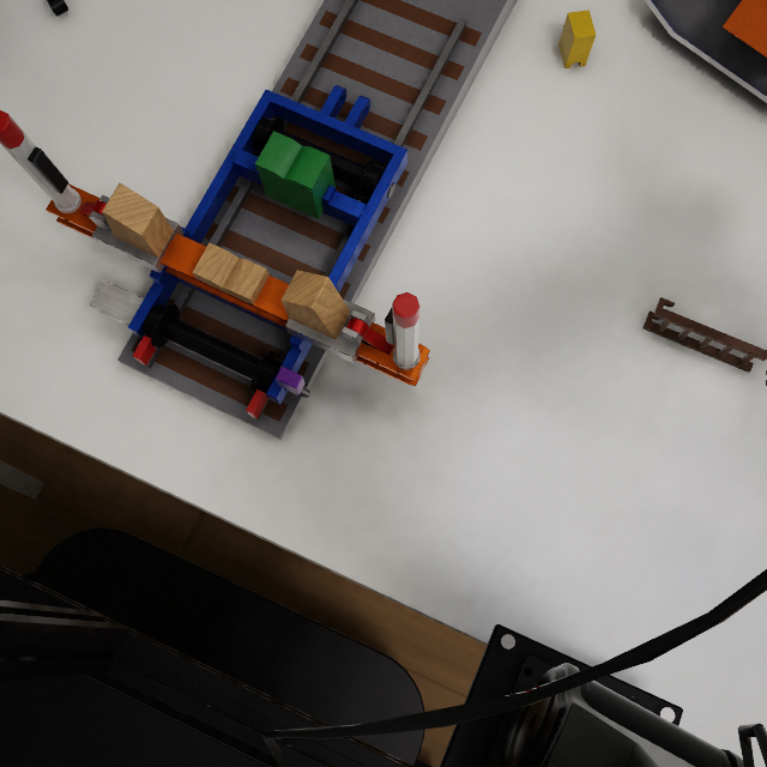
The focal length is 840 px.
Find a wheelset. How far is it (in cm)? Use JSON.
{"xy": [163, 324], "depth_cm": 59.2}
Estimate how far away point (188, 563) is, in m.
1.13
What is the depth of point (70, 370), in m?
0.62
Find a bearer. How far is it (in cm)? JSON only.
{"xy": [83, 212], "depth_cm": 57.8}
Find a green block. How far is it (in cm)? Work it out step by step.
Location: (278, 163)
Edge pixels: (259, 158), (326, 188)
Size in pixels = √((326 − 259)² + (188 − 158)²) = 73 px
Physical size ≈ 5.2 cm
Depth = focal length × physical size ÷ size in pixels = 840 × 5.2 ÷ 73 = 59.8 cm
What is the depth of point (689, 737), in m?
0.38
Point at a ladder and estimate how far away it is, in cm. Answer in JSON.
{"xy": [720, 355], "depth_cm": 62.2}
